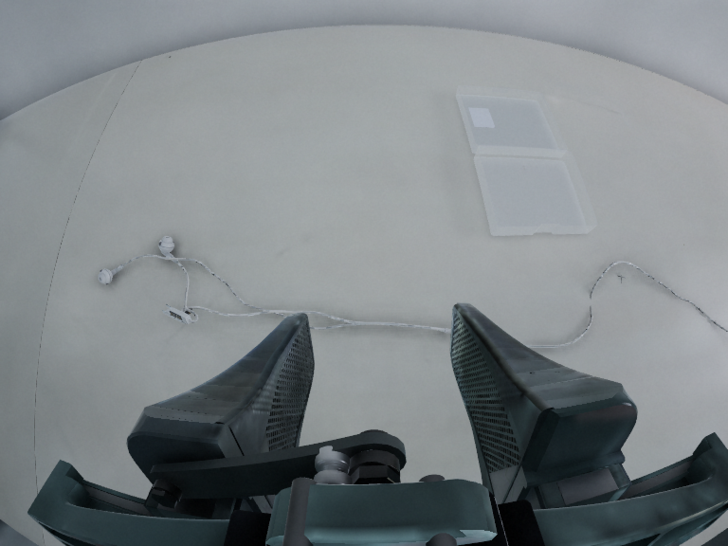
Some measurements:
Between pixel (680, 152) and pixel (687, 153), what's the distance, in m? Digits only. 0.022
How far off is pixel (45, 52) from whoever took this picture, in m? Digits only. 0.338
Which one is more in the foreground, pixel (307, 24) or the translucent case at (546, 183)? translucent case at (546, 183)
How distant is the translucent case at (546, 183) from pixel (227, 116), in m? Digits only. 0.355
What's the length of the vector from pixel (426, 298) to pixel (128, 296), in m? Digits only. 0.276
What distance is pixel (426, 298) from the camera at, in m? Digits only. 0.281
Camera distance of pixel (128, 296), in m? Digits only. 0.286
